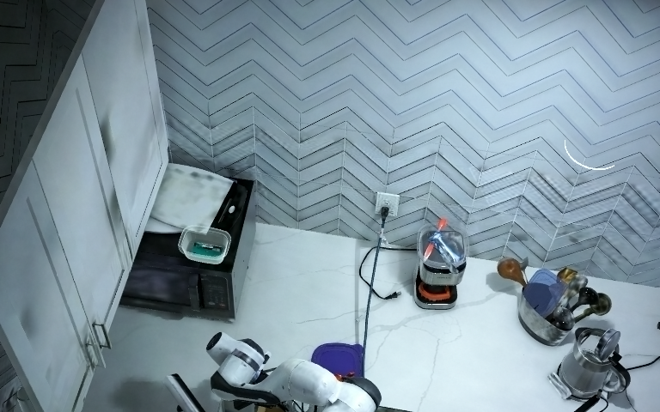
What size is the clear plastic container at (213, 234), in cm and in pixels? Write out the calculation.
True span: about 15.7 cm
Opposite edges: (180, 238), (228, 250)
Apparent span = sqrt((228 - 180)^2 + (250 - 238)^2) = 49 px
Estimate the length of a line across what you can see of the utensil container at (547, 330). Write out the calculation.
True span: about 18.5 cm
Opposite edges: (519, 305), (563, 339)
Apparent span = sqrt((563 - 519)^2 + (339 - 305)^2) = 56 px
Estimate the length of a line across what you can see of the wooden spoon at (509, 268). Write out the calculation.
True span: about 9.7 cm
Opposite edges: (497, 263), (523, 275)
Apparent span = sqrt((523 - 497)^2 + (275 - 263)^2) = 29 px
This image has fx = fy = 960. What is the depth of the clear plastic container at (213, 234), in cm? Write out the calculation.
Distance = focal length * true span / apparent span = 960 * 15.7 / 49 = 307.6 cm
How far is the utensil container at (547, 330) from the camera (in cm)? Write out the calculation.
Distance = focal length * true span / apparent span = 960 * 18.5 / 56 = 317.1 cm
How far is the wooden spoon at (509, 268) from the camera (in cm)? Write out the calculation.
Distance = focal length * true span / apparent span = 960 * 9.7 / 29 = 321.1 cm
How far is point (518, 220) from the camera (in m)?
3.27
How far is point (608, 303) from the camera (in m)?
3.07
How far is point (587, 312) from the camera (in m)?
3.11
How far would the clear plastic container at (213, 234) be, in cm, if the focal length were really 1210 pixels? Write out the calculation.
Distance = focal length * true span / apparent span = 1210 * 15.7 / 49 = 387.7 cm
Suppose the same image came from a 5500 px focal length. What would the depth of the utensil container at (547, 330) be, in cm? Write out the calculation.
Distance = focal length * true span / apparent span = 5500 * 18.5 / 56 = 1817.0 cm
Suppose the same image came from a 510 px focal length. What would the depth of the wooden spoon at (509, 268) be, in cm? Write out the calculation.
Distance = focal length * true span / apparent span = 510 * 9.7 / 29 = 170.6 cm
